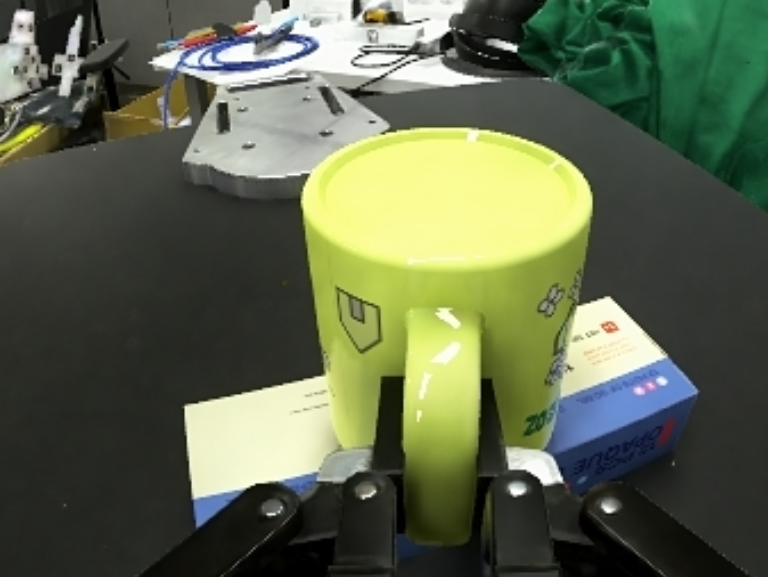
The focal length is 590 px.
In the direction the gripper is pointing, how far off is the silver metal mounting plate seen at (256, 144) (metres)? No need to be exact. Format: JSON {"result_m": 0.36}
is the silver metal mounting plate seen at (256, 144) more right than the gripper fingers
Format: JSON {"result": false}
